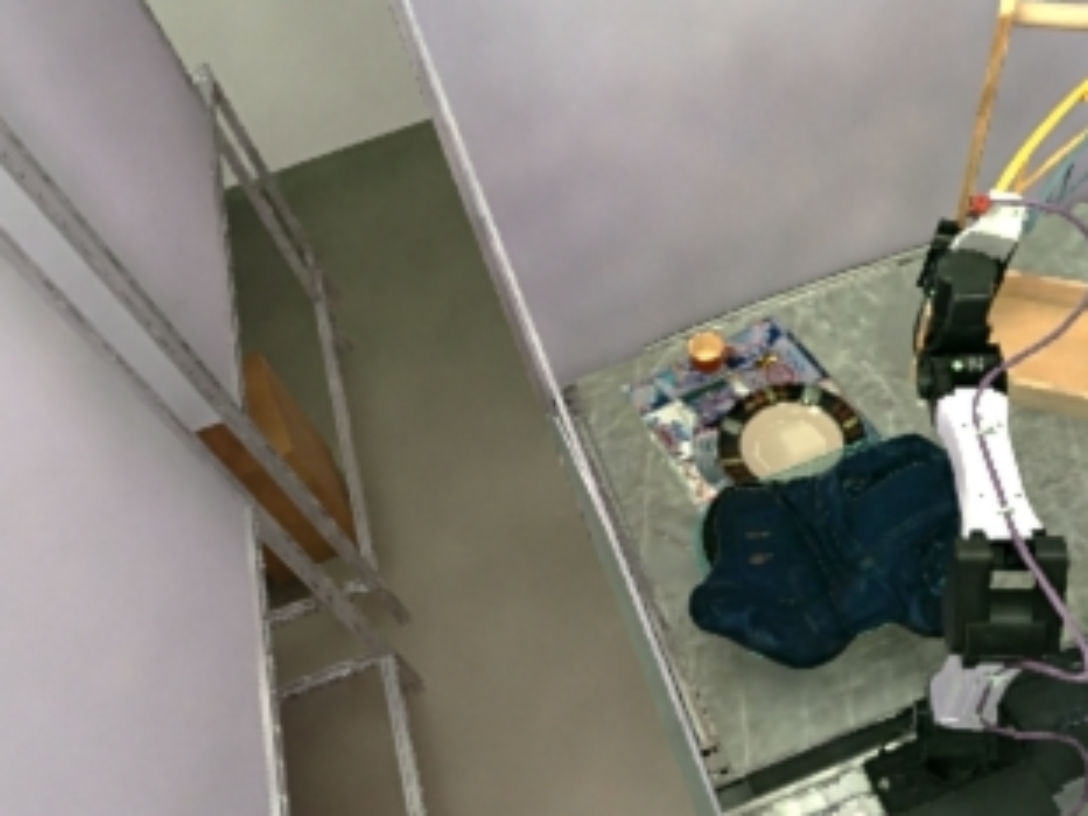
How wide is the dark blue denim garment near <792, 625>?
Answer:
0.18 metres
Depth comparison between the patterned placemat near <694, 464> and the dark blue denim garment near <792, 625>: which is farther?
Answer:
The patterned placemat
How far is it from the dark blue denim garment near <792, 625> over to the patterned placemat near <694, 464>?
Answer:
0.38 metres
